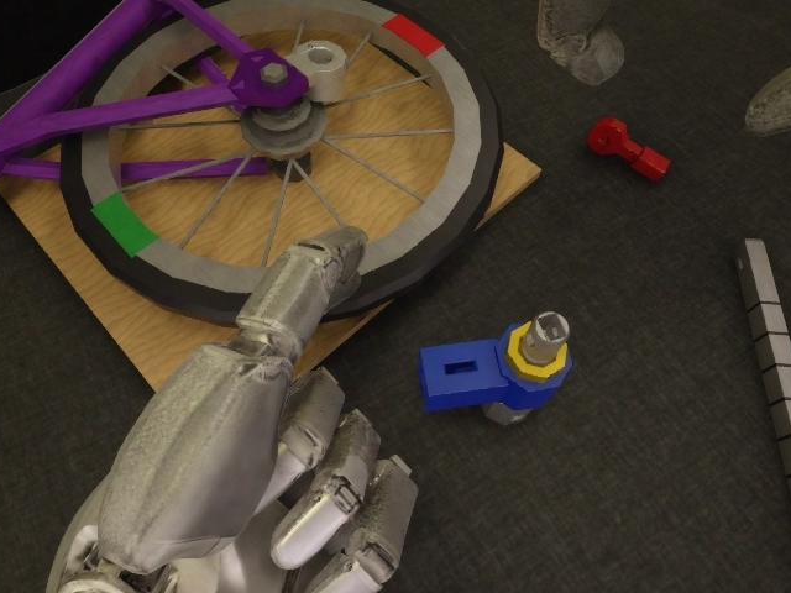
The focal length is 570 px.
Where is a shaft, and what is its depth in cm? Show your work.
Location: (541, 340)
Endpoints: (528, 328), (559, 349)
Apparent size = sqrt((559 - 528)^2 + (349 - 328)^2) = 37 px
Real size ≈ 1.6 cm
Depth = focal length * real size / apparent size = 570 * 1.6 / 37 = 24.6 cm
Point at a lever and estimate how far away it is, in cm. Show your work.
Location: (638, 159)
Endpoints: (592, 128), (668, 166)
Apparent size = sqrt((668 - 592)^2 + (166 - 128)^2) = 85 px
Real size ≈ 5.8 cm
Depth = focal length * real size / apparent size = 570 * 5.8 / 85 = 38.9 cm
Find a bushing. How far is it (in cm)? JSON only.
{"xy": [540, 372], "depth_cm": 25.3}
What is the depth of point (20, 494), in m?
0.306
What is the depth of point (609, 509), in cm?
30.3
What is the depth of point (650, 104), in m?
0.437
